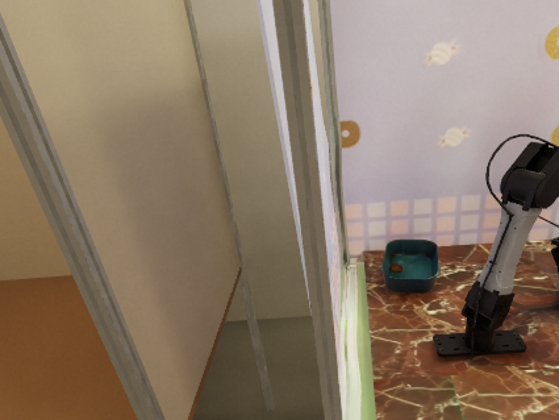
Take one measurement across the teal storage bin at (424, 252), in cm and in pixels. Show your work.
True size ≈ 17.1 cm
Opposite edges: (381, 266), (438, 266)
Size in the image = 438 − 381 = 57 px
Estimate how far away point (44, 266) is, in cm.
150.5
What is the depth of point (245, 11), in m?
1.65
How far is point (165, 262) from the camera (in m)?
0.84
